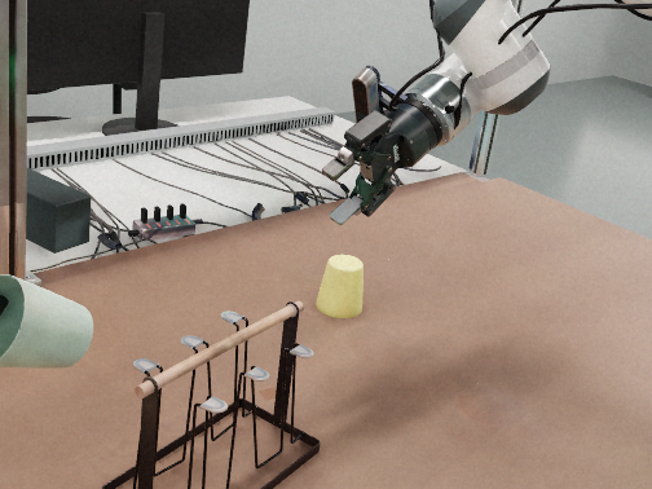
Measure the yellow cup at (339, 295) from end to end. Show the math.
Physical span ≈ 10.1 cm
Edges: (338, 318), (342, 255)
Apparent span = √((342 − 338)² + (318 − 255)²) = 63 px
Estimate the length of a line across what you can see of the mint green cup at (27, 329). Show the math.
Physical span ≈ 7.3 cm
Edges: (26, 368), (29, 282)
Apparent span = √((29 − 26)² + (368 − 282)²) = 86 px
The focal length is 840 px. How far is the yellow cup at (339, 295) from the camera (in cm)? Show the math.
Depth = focal length × physical span / apparent span = 840 × 10.1 / 63 = 134.7 cm
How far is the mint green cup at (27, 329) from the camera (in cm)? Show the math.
Depth = focal length × physical span / apparent span = 840 × 7.3 / 86 = 71.3 cm
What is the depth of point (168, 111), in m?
2.280
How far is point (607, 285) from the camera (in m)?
1.639
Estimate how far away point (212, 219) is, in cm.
167.0
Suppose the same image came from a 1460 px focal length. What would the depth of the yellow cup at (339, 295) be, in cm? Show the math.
Depth = focal length × physical span / apparent span = 1460 × 10.1 / 63 = 234.1 cm
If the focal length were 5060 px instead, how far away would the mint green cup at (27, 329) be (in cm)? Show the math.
Depth = focal length × physical span / apparent span = 5060 × 7.3 / 86 = 429.5 cm
